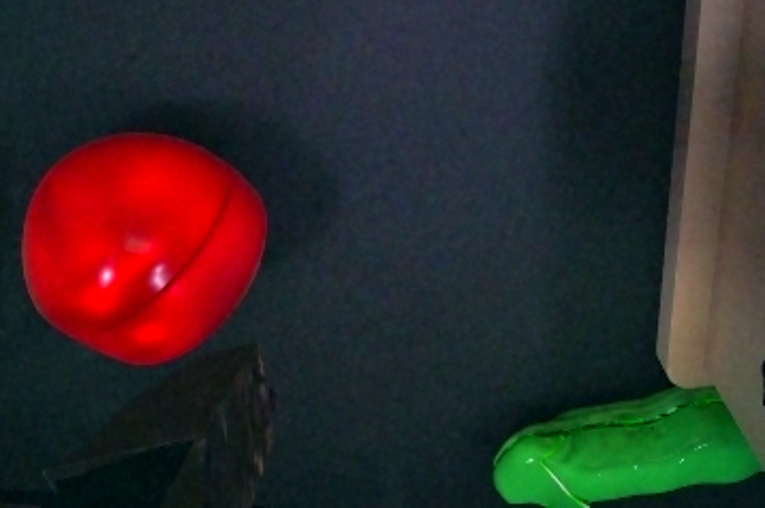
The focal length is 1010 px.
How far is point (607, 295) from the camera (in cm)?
30.2
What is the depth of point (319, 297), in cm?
29.2
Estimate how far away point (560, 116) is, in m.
0.27
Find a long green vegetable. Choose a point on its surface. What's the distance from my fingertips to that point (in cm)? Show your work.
Where the fingertips would meet: pixel (515, 363), depth ≈ 13.5 cm
Long green vegetable: pixel (565, 477), depth ≈ 30.0 cm
Ahead = object depth − fingertip depth = 30.0 − 13.5 = 16.5 cm
Right of the fingertips ≈ 3.7 cm
Down from the fingertips ≈ 6.0 cm
Total distance = √(ahead² + right² + down²) = √(16.5² + 3.7² + 6.0²) = 17.9 cm
